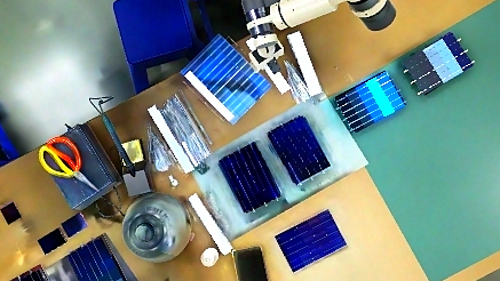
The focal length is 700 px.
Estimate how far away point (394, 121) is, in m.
1.956
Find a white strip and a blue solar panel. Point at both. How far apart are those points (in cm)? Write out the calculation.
White strip: at (302, 55), depth ≈ 197.6 cm
Blue solar panel: at (227, 73), depth ≈ 200.7 cm
Offset in the image plane ≈ 22.0 cm
Depth offset = 200.7 - 197.6 = 3.1 cm
Total distance = √(offset in the image plane² + depth offset²) = √(22.0² + 3.1²) = 22.2 cm
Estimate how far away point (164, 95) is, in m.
2.017
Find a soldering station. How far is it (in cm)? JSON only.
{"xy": [94, 168], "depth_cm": 190.8}
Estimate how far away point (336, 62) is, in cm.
198.6
